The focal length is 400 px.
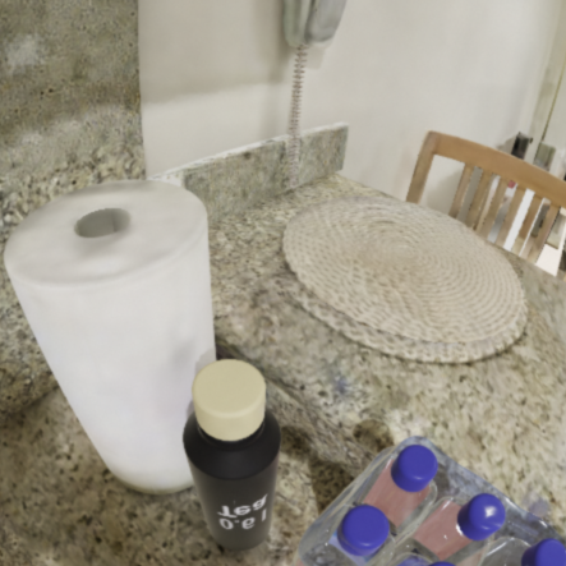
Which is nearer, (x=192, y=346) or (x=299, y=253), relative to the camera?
(x=192, y=346)

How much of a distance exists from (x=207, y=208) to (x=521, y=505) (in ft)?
1.76

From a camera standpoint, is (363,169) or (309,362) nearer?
(309,362)

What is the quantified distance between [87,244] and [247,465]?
0.562ft

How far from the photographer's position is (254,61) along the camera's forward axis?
52.8 cm

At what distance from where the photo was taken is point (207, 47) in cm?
45.6

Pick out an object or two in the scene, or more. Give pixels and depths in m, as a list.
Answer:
- wall phone handset [322,19]: 0.498 m
- round woven placemat [372,272]: 0.521 m
- dark bottle [240,464]: 0.222 m
- wooden chair [473,153]: 0.843 m
- paper towel roll [133,295]: 0.221 m

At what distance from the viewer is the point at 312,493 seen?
393mm

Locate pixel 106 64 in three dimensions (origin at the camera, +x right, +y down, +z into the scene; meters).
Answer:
(-0.184, -0.232, 0.351)

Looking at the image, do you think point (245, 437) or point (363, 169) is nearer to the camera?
point (245, 437)

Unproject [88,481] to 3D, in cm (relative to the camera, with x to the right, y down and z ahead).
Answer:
(-22.4, 21.8, 37.7)

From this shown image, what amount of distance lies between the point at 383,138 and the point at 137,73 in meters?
0.71

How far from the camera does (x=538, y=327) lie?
18.36 inches

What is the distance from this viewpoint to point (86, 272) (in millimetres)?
213

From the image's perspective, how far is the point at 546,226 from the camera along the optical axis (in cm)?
79.2

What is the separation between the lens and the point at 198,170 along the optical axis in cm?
52.7

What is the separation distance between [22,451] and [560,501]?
599mm

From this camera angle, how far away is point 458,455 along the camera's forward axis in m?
0.31
